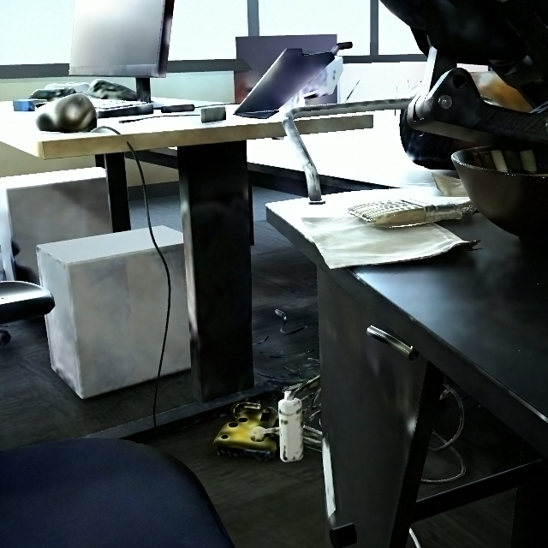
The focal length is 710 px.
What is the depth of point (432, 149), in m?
1.654
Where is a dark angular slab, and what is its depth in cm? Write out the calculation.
Position in the image: (299, 71)
Opposite edges: (276, 59), (301, 88)
Size in pixels = √((301 − 276)² + (88 − 59)²) = 38 px
Physical size ≈ 8.8 cm
Distance from the camera = focal length × physical size ÷ size in pixels = 710 × 8.8 ÷ 38 = 164.4 cm
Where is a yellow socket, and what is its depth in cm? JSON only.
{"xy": [240, 443], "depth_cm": 157.9}
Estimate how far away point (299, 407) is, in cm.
154.7
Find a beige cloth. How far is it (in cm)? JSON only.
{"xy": [360, 235], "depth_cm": 54.5}
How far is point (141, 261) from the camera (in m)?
1.881
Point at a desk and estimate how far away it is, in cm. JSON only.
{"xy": [231, 357], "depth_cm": 180.0}
